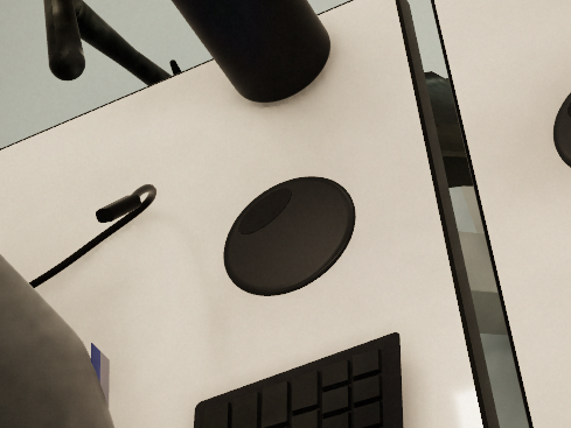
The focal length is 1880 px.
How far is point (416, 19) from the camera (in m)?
2.453
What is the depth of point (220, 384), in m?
1.123
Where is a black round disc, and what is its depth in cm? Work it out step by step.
Location: (271, 245)
Edges: (238, 286), (340, 184)
Size in the image = sqrt((340 - 238)^2 + (286 - 184)^2) = 144 px
Real size ≈ 9.1 cm
Depth = focal length * real size / size in the image = 1880 * 9.1 / 144 = 118.8 cm
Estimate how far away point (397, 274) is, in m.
1.120
